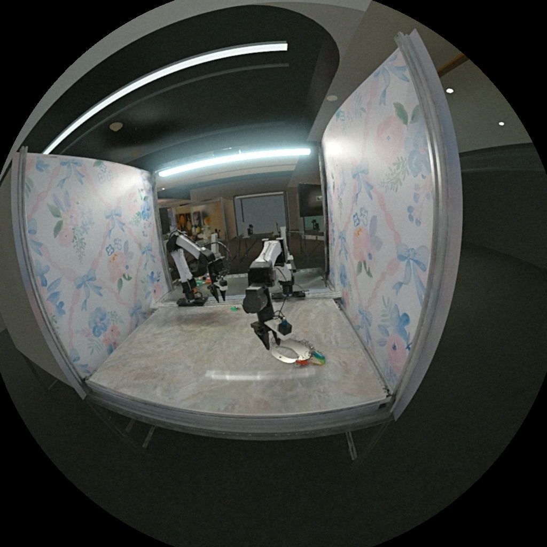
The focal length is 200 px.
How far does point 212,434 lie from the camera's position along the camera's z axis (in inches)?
18.40

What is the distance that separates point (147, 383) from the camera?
0.547 metres

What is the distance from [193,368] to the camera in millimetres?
643

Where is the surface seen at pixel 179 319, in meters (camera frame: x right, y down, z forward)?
(-0.521, 0.254, 1.010)

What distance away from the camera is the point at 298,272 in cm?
164.5

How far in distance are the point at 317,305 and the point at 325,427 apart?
664mm

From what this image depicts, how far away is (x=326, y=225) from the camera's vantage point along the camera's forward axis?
1.276m

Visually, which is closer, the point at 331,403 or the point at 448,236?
the point at 448,236

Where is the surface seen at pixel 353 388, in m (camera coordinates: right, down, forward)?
(0.241, 0.345, 0.503)

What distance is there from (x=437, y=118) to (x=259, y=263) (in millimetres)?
636

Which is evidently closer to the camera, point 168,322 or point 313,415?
point 313,415

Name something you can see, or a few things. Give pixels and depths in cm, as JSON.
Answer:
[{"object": "key holder plate", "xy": [300, 348], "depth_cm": 72.0}]

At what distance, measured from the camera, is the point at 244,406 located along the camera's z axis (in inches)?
19.13

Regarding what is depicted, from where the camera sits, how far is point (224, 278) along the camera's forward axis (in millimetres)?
1639

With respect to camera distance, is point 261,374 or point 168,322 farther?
point 168,322

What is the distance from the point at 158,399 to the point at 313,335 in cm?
64.3

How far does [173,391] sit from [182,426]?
123 mm

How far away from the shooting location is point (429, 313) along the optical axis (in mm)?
331
